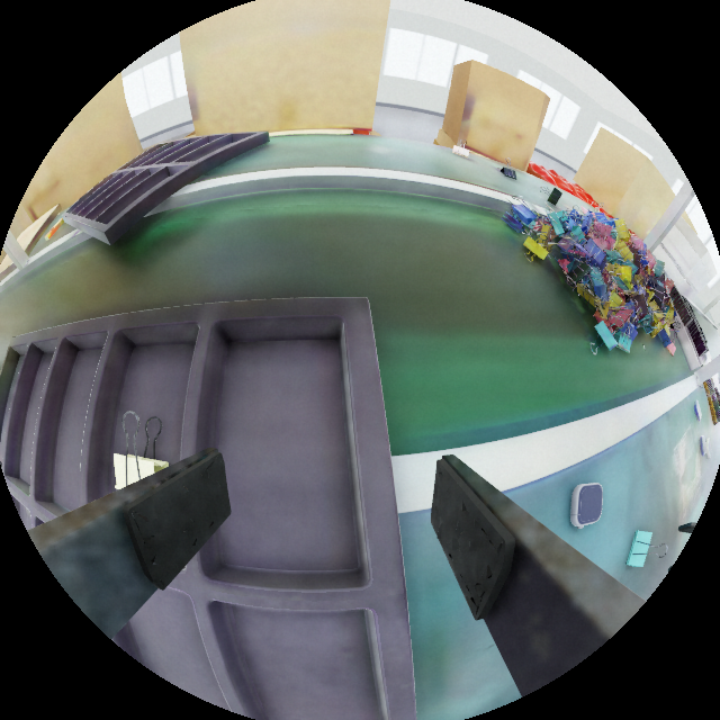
The distance between the lens and the dark compartment tray at pixel (163, 169) is 0.319 m.
The camera sees the point at (342, 147) at a depth of 0.409 m.
Of the point at (245, 125) and the point at (146, 273), the camera is closer to the point at (146, 273).
The distance from the dark compartment tray at pixel (163, 169) to the point at (314, 268) is 0.469 m.
The estimated depth of the point at (291, 479) from the camera is 0.146 m.
The point at (86, 312) lies at roughly 0.214 m from the camera.
